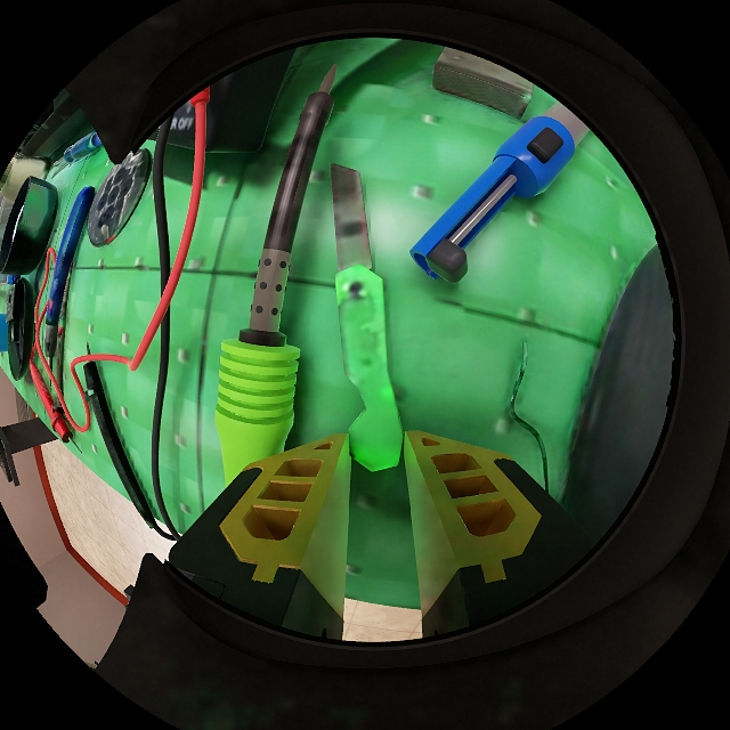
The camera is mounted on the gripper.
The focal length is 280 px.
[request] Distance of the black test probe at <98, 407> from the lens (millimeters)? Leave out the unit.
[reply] 108
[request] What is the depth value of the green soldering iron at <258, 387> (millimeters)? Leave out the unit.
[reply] 76
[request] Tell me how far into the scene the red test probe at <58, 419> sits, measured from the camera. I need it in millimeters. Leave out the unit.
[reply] 119
